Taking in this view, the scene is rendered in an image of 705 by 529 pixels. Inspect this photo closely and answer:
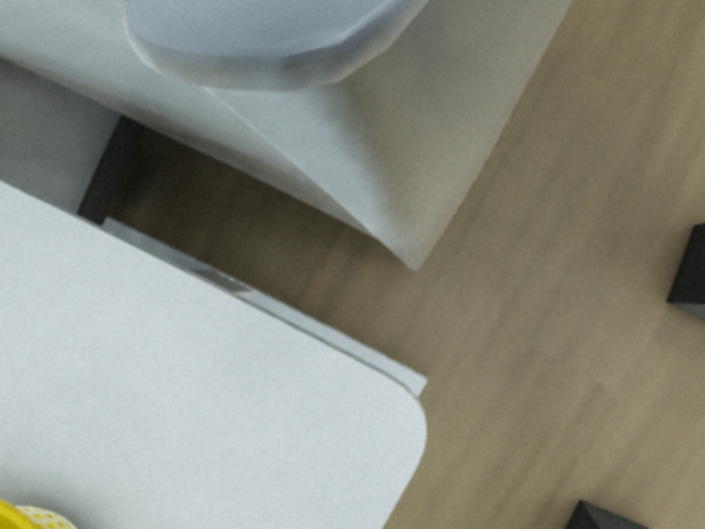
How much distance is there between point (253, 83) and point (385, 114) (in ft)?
0.062

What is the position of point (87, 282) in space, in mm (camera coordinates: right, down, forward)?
(-142, 6, 334)

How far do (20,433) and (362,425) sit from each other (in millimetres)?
200

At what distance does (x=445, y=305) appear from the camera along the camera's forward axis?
1048mm

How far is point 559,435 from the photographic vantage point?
1016mm

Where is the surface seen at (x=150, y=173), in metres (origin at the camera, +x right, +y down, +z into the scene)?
(-0.351, -0.169, 1.118)

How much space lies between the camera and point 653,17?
1027 mm

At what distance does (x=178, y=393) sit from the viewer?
325 mm

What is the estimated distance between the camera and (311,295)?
107.4cm

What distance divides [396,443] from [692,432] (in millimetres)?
898

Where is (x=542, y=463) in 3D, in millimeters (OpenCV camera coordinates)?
(320, 319, 1017)

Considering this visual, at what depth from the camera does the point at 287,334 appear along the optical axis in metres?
0.320

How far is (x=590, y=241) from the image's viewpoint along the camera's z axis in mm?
1025

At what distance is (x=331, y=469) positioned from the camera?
31.4 cm

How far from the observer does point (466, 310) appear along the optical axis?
1.044 meters

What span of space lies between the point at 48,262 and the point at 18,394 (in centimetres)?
7.9
